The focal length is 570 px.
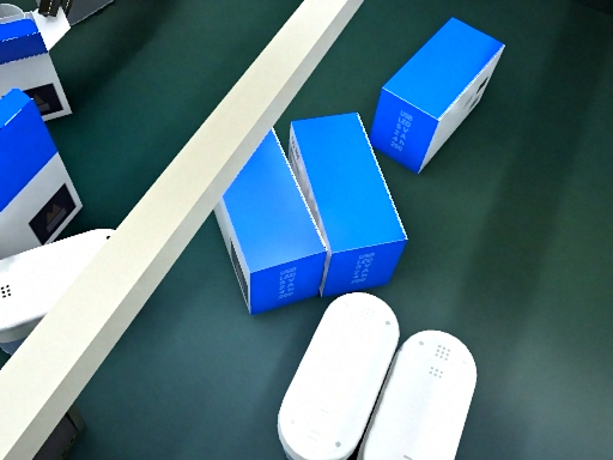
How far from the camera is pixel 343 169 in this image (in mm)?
660

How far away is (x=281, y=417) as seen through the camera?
53.0cm

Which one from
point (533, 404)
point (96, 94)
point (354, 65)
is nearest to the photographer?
point (533, 404)

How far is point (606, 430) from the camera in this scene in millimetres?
637

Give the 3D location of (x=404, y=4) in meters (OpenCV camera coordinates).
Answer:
(0.172, -0.397, 1.004)

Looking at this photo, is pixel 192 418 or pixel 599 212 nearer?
pixel 192 418

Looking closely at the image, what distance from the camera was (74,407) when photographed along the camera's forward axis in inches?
20.87

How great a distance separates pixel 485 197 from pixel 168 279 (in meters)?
0.44

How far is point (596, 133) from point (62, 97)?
0.79m

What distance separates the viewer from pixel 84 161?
2.540ft

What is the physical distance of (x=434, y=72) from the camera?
75.7 centimetres

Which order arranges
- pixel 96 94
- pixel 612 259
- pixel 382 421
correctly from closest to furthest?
pixel 382 421 → pixel 612 259 → pixel 96 94

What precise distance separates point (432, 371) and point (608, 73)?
67.3 cm

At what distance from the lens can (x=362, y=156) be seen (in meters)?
0.67

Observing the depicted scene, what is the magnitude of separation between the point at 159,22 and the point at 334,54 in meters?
0.29

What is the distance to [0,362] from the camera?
62.5 cm

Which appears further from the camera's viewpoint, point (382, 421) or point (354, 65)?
point (354, 65)

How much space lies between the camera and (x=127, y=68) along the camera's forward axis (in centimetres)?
87.0

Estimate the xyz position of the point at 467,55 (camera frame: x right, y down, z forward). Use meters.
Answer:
(0.220, -0.238, 0.780)

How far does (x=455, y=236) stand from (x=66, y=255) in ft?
1.57

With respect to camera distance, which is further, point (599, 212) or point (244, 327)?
point (599, 212)

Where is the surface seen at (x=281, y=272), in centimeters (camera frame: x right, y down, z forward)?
(-2.6, 4.5, 60.9)

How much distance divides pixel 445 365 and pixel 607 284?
0.31 meters
